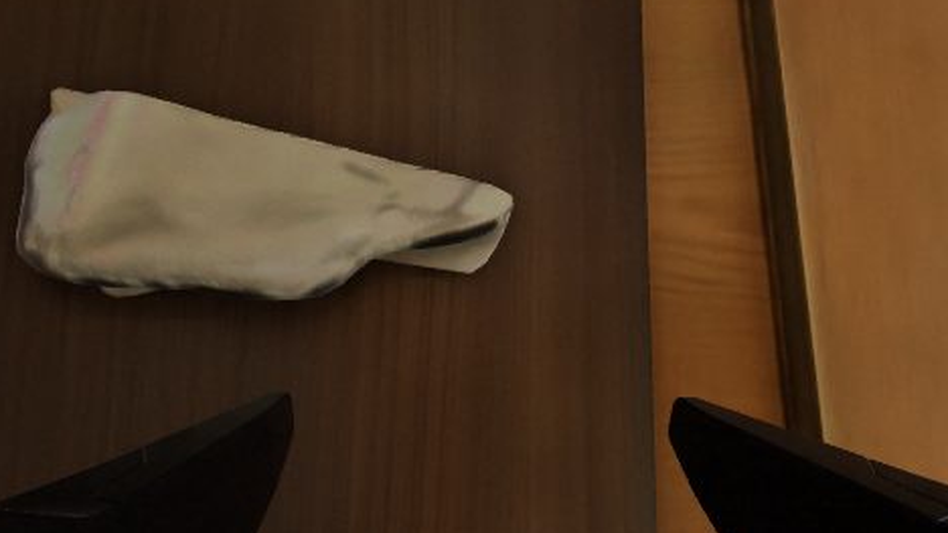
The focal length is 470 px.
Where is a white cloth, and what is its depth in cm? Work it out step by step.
Pixel: (110, 197)
Endpoints: (239, 297), (282, 131)
Apparent size = √((282 - 239)² + (297 - 131)²) = 171 px
Real size ≈ 7.2 cm
Distance = focal length · real size / apparent size = 470 · 7.2 / 171 = 19.8 cm
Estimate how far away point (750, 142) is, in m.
0.24
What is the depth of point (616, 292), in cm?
21.1
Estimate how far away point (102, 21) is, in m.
0.22
